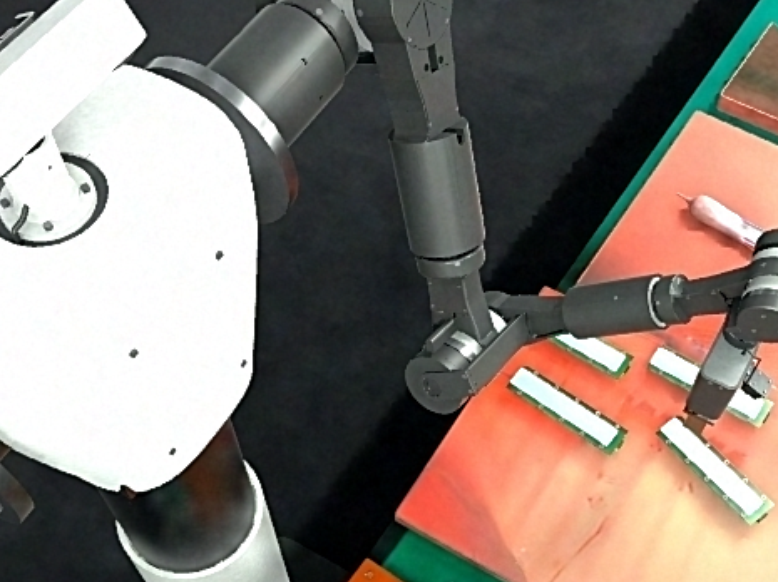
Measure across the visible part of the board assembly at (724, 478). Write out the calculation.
Real span ≈ 16.6 cm
Edges: (667, 423), (764, 517)
Span in pixels = √((764 - 667)² + (517 - 423)²) = 135 px
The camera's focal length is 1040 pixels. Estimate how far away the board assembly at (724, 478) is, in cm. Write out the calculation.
Distance = focal length × real span / span in pixels = 1040 × 16.6 / 135 = 127.9 cm
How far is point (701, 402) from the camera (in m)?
1.152
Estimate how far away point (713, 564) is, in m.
1.288
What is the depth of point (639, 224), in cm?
154.9
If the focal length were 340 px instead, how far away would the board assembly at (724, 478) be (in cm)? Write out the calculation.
Distance = focal length × real span / span in pixels = 340 × 16.6 / 135 = 41.8 cm
